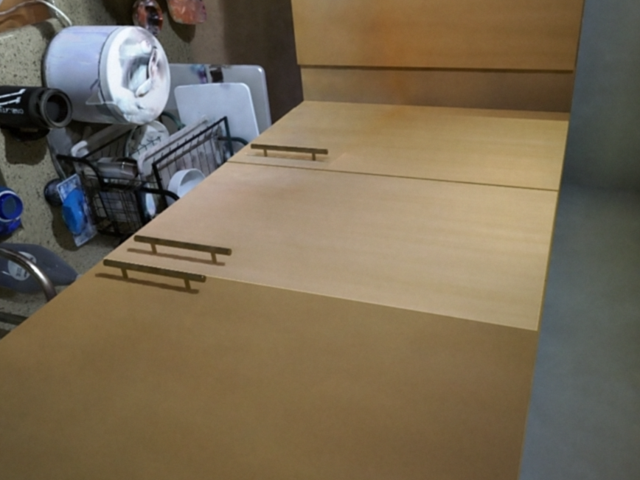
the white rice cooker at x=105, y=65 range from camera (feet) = 5.1
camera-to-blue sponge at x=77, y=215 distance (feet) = 5.6
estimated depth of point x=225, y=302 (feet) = 3.1
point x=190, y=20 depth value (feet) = 6.8
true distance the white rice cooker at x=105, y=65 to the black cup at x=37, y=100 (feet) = 0.6
